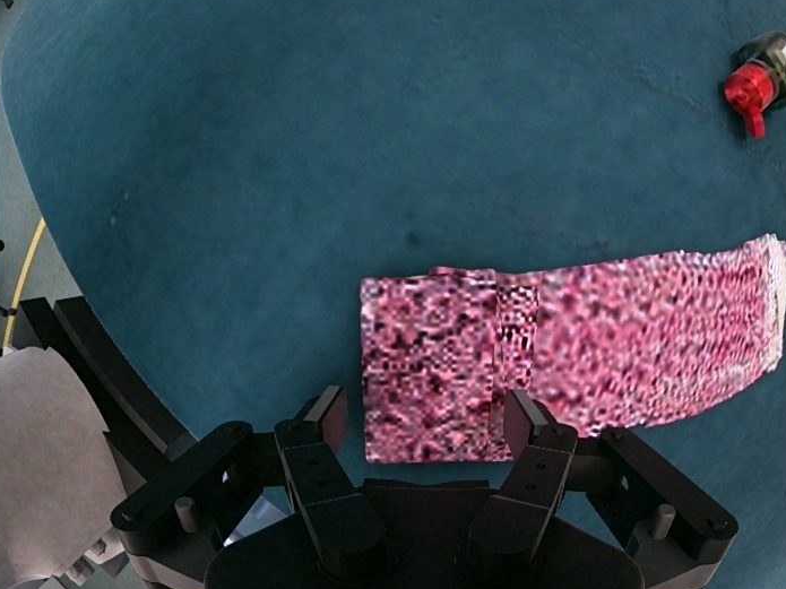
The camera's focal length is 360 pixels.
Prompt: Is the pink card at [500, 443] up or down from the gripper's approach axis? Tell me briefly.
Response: It's down in the gripper's frame.

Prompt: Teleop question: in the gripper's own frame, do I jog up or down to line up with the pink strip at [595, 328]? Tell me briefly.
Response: You'd move up.

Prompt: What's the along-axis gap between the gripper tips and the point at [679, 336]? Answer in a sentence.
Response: Along the tool axis, the point at [679, 336] sits beyond the tool tip by 14 millimeters.

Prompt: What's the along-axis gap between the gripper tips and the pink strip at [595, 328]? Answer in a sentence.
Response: Along the tool axis, the pink strip at [595, 328] sits beyond the tool tip by 14 millimeters.

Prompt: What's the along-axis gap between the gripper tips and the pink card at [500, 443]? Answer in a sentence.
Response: Along the tool axis, the pink card at [500, 443] sits beyond the tool tip by 9 millimeters.

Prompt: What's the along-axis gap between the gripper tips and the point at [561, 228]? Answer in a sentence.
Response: Along the tool axis, the point at [561, 228] sits beyond the tool tip by 16 millimeters.

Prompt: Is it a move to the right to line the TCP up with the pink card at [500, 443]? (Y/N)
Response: Y.

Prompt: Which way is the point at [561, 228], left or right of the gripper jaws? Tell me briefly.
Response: Measured against the claw, the point at [561, 228] lies right.

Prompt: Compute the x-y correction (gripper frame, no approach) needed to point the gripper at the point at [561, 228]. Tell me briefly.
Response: It's 62 millimeters right and 78 millimeters up.

